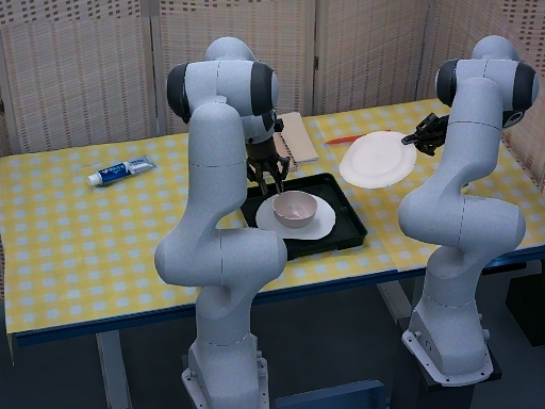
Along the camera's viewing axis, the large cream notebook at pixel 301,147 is 9 ft out.
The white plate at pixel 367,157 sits 8 ft from the camera.
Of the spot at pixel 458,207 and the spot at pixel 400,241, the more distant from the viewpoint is the spot at pixel 400,241.
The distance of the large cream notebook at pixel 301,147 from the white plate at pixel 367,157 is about 1 ft.
